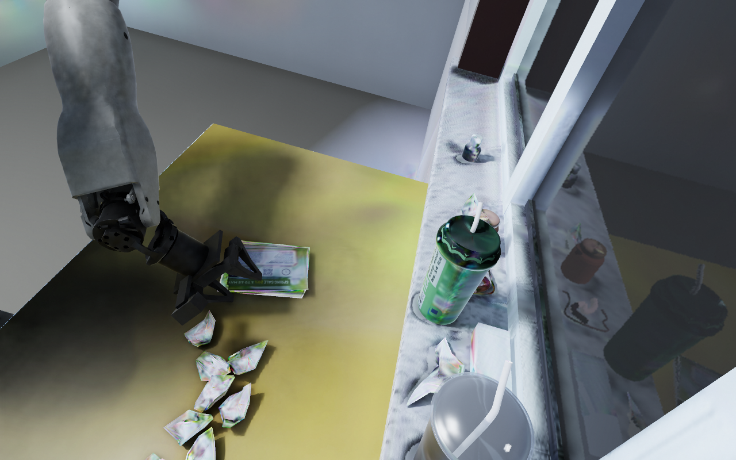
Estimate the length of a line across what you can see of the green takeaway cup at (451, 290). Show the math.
True span ≈ 6.2 cm
Opposite edges: (424, 278), (469, 299)
Apparent span = √((469 - 424)² + (299 - 278)²) = 50 px
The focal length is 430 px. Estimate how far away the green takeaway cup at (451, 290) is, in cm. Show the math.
Distance from the camera = focal length · true span / apparent span = 430 · 6.2 / 50 = 53.3 cm
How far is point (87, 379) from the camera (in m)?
0.62
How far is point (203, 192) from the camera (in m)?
0.95
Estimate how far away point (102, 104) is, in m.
0.57
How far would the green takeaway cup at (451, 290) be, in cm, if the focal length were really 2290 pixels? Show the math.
Distance from the camera = focal length · true span / apparent span = 2290 · 6.2 / 50 = 284.0 cm
